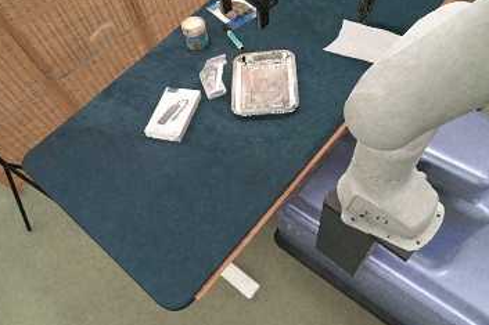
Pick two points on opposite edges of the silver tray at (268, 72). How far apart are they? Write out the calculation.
Physical span ≈ 18.9 cm
Opposite edges: (231, 85), (297, 80)
Span in the image = √((297 − 231)² + (85 − 80)²) = 66 px
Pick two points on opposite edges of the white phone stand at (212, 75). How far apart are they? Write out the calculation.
Physical span ≈ 11.6 cm
Opposite edges: (211, 99), (213, 56)
Span in the image = √((213 − 211)² + (99 − 56)²) = 43 px
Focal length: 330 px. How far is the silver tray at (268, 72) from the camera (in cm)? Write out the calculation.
Depth = focal length × physical span / span in the image = 330 × 18.9 / 66 = 94.5 cm
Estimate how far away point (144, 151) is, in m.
0.888
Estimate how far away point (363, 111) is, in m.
0.399
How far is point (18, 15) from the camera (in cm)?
124.4
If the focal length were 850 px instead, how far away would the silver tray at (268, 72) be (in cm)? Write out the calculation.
Depth = focal length × physical span / span in the image = 850 × 18.9 / 66 = 243.4 cm
